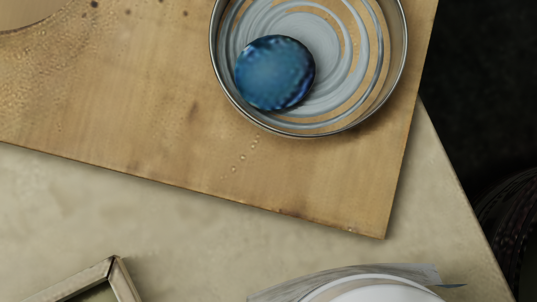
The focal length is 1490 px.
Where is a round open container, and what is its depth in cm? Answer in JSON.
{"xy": [304, 27], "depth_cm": 68.2}
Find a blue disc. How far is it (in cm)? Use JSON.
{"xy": [262, 79], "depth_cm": 66.0}
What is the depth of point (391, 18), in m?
0.67
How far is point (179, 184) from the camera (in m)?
0.68
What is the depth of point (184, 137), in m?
0.68
